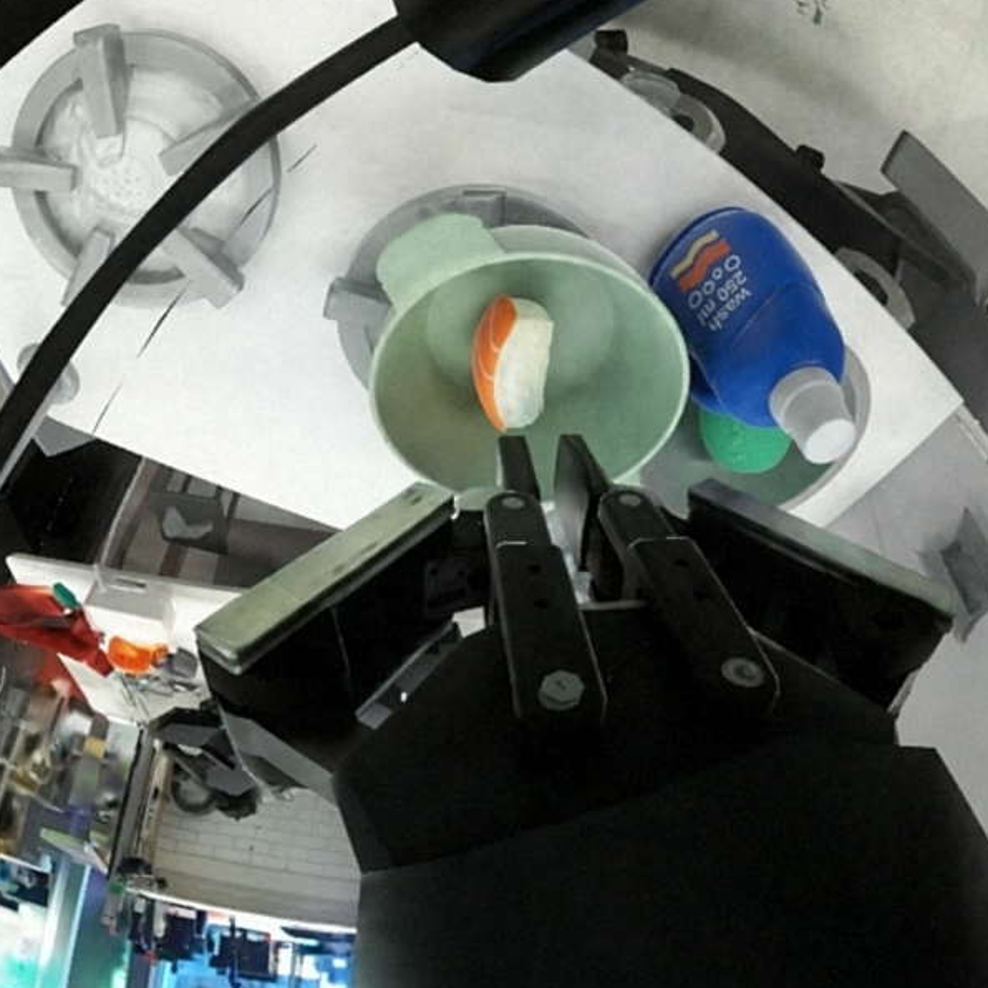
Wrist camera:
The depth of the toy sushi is 23 cm.
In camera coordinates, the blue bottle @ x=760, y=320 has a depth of 19 cm.
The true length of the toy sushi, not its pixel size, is 5 cm.
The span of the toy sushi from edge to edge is 3 cm.
